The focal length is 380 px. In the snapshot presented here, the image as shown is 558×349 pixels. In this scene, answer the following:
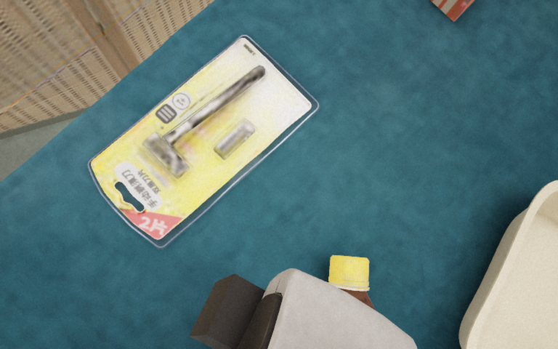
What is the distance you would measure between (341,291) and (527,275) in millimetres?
287

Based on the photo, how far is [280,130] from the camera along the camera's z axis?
0.353 meters

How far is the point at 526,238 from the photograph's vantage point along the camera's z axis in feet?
1.164

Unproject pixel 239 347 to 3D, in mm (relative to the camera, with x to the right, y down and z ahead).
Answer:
(-14, 62, 138)

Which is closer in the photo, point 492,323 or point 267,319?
point 267,319

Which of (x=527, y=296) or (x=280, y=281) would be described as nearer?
(x=280, y=281)

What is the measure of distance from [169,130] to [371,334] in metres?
0.260

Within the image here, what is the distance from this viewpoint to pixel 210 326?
143mm

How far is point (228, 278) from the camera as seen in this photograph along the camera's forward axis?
15.8 centimetres

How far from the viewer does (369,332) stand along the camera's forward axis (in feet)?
0.467

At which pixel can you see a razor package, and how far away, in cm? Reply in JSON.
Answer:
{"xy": [160, 146], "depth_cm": 32.4}

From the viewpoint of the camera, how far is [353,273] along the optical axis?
290 millimetres

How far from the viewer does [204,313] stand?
160 millimetres

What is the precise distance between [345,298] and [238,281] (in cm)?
4.2

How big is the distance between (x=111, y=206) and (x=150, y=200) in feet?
0.106

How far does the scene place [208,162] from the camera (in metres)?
0.341

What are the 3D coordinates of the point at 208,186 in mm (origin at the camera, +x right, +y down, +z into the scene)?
(-62, 10, 337)
